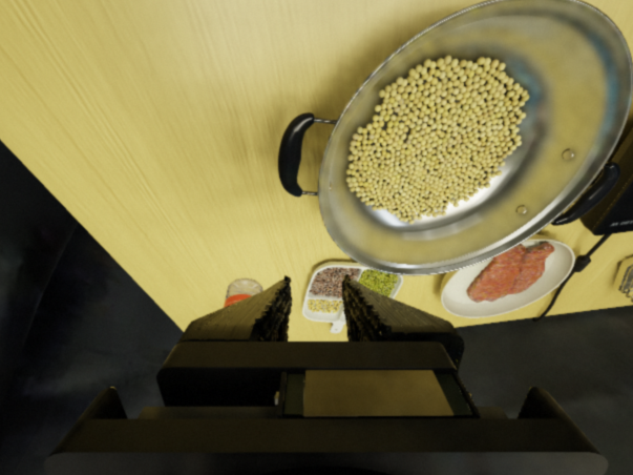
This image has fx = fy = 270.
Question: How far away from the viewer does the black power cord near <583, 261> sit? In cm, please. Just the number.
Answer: 44.9

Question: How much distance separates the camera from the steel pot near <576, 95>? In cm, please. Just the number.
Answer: 24.9

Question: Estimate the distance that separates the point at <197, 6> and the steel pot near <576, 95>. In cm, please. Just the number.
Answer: 34.3

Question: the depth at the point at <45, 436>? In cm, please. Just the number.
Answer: 59.4

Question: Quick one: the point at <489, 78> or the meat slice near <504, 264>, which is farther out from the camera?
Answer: meat slice near <504, 264>

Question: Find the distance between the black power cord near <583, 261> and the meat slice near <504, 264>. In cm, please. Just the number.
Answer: 12.9

